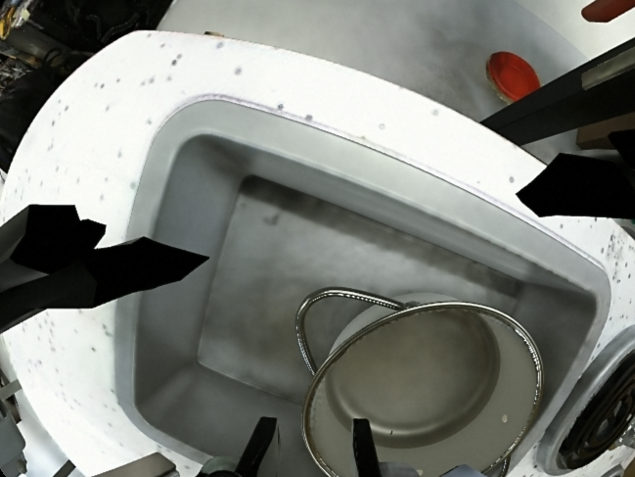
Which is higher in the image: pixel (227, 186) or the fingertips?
pixel (227, 186)
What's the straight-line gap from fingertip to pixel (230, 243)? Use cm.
12.1 cm
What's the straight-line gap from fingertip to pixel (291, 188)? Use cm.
13.0 cm
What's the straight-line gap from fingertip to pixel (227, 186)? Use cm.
13.2 cm
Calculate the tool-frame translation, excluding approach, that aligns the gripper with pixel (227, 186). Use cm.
5.3 cm to the left, 11.1 cm up
